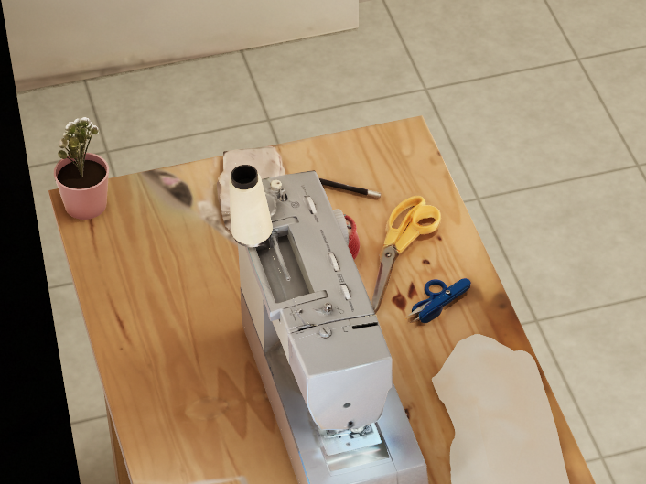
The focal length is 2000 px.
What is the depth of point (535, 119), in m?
4.359
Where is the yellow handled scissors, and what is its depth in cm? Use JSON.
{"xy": [414, 215], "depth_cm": 304.7}
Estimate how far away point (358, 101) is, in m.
4.399
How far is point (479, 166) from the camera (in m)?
4.262
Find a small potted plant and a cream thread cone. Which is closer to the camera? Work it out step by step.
Small potted plant: pixel (80, 184), depth ≈ 303.6 cm
Cream thread cone: pixel (243, 186), depth ≈ 255.5 cm
Depths: 255.5 < 303.6
Closer: cream thread cone
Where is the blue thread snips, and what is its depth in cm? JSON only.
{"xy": [445, 296], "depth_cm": 294.4}
